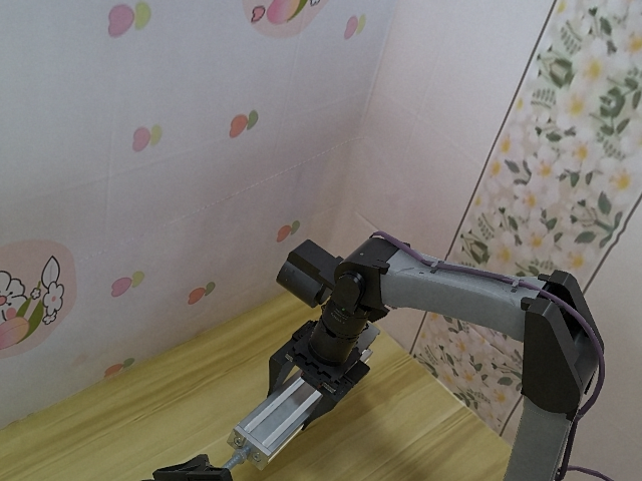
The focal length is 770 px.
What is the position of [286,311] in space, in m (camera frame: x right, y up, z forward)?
(-0.061, -0.124, 1.354)

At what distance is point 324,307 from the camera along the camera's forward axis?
1.03m

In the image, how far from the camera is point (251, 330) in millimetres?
1303

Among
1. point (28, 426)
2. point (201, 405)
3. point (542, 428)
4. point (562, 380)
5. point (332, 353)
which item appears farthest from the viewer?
point (201, 405)

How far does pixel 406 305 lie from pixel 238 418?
15.53 inches

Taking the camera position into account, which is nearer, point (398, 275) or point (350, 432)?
point (398, 275)

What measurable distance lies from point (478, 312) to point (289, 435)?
31.8 cm

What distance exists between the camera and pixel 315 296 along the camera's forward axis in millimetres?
980

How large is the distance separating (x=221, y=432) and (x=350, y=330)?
297mm

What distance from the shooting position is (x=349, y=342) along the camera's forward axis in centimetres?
99.4

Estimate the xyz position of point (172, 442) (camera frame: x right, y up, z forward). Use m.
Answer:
(-0.214, -0.290, 1.106)

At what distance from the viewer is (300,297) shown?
3.259ft

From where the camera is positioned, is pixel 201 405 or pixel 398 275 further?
pixel 201 405

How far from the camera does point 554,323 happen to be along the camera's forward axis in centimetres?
78.6

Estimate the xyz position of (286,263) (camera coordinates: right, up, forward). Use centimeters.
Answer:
(-4.4, -2.9, 99.0)

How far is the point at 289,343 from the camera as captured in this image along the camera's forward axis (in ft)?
3.47

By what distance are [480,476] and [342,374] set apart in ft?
1.06

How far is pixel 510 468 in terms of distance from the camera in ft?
3.06

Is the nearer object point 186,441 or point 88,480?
point 88,480

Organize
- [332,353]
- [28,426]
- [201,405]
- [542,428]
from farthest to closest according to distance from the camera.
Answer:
1. [201,405]
2. [28,426]
3. [332,353]
4. [542,428]

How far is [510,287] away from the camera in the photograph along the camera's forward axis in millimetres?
835

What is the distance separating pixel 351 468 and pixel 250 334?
11.42 inches

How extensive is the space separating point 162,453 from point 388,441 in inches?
13.53
